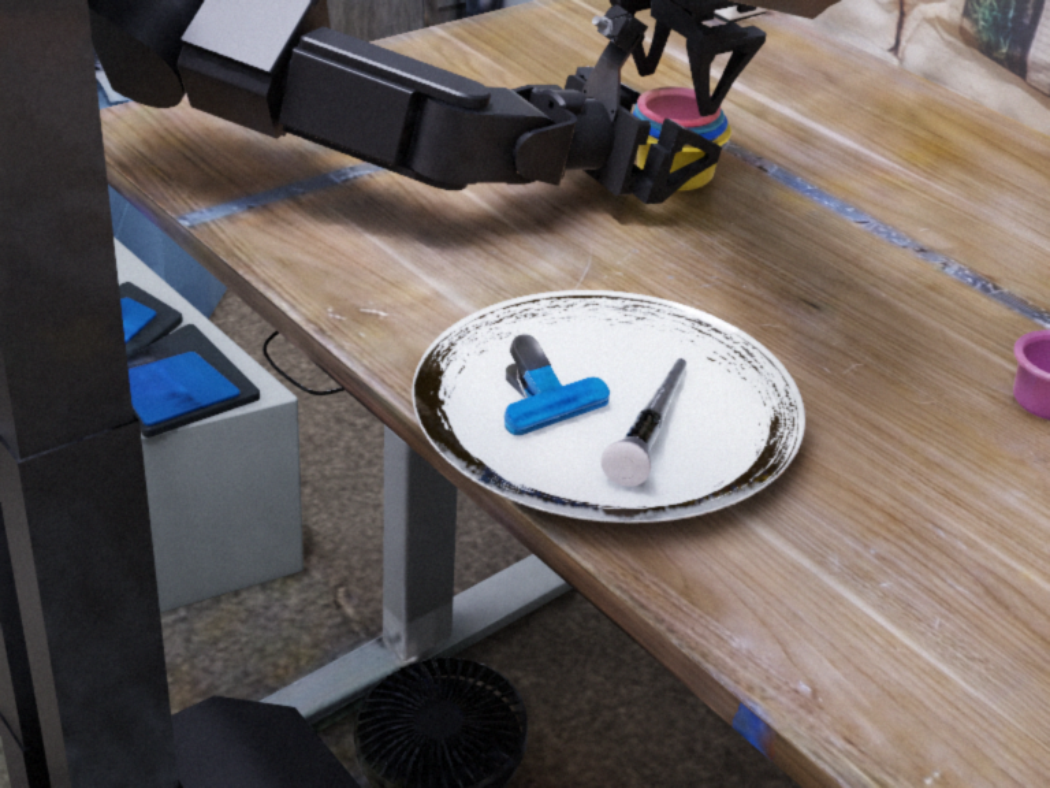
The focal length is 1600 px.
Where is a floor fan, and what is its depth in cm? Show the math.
Pixel: (416, 723)
Edges: (354, 722), (527, 722)
Span in pixels = 527 - 354 = 173 px
True span ≈ 20.7 cm
Depth = focal length · true span / span in pixels = 1600 · 20.7 / 173 = 191.4 cm
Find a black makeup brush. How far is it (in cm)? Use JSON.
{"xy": [635, 458], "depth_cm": 100.0}
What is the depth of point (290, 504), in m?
2.14
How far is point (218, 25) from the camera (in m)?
1.21
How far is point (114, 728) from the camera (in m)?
1.07
